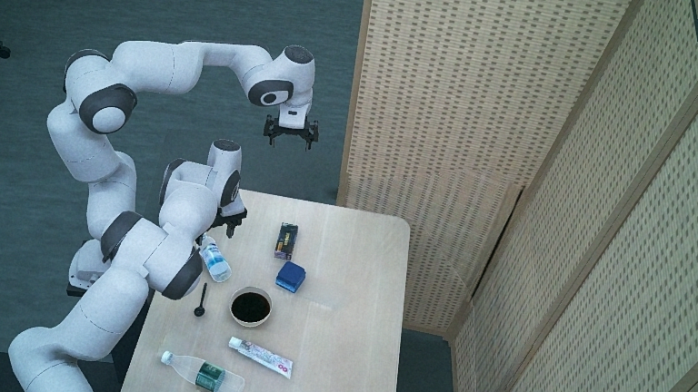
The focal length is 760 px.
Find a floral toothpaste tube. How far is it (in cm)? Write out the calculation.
Position in the image: (270, 358)
Opposite edges: (240, 343), (290, 370)
Size in the image = √((290 - 240)² + (370 - 343)²) = 57 px
Physical size ≈ 15.0 cm
Depth = focal length · physical size / size in the image = 760 · 15.0 / 57 = 200.0 cm
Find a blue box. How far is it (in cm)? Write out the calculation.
Position in the image: (285, 277)
Opposite edges: (284, 288), (297, 264)
Size in the image = √((297 - 284)² + (288 - 264)²) = 27 px
Physical size ≈ 7.5 cm
Depth = focal length · physical size / size in the image = 760 · 7.5 / 27 = 211.1 cm
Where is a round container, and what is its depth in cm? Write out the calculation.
Position in the image: (253, 305)
Opposite edges: (235, 320), (265, 290)
Size in the image = √((265 - 235)² + (320 - 290)²) = 42 px
Physical size ≈ 12.1 cm
Depth = focal length · physical size / size in the image = 760 · 12.1 / 42 = 219.0 cm
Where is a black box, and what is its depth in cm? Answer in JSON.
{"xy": [284, 245], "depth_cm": 223.9}
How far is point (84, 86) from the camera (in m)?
1.58
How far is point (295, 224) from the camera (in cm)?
233.1
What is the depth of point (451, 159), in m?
2.20
